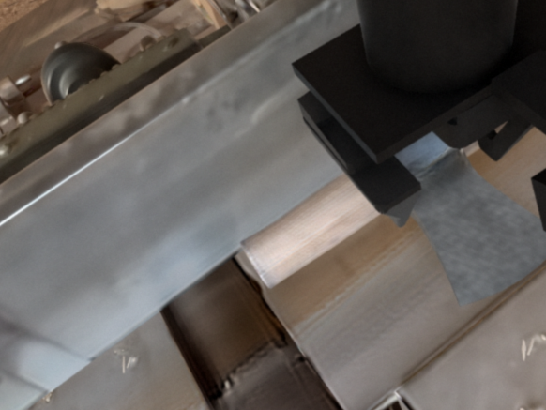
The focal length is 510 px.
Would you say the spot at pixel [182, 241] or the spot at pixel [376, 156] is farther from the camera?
spot at pixel [182, 241]

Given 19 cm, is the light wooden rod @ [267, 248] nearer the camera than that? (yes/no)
No

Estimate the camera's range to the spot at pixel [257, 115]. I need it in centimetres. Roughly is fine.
26

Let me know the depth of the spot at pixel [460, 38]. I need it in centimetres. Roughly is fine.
17

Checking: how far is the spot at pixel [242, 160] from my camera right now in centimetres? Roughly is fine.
27

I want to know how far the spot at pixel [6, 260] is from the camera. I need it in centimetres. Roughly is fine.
24

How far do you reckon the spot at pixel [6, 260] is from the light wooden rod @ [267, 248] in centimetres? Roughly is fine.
13

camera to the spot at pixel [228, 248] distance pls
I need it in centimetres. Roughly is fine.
31

